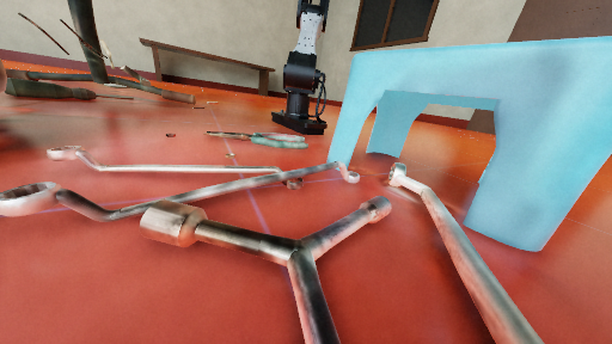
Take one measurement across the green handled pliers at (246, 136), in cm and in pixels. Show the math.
Physical span ≈ 16.7 cm
Opposite edges: (205, 132), (308, 143)
Span in pixels = sqrt((308 - 205)^2 + (143 - 132)^2) = 104 px
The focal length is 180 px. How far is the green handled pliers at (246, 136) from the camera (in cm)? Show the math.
Distance = focal length * physical span / span in pixels = 180 * 16.7 / 104 = 28.9 cm
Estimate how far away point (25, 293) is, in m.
0.069
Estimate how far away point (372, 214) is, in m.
0.132
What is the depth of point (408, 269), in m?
0.105
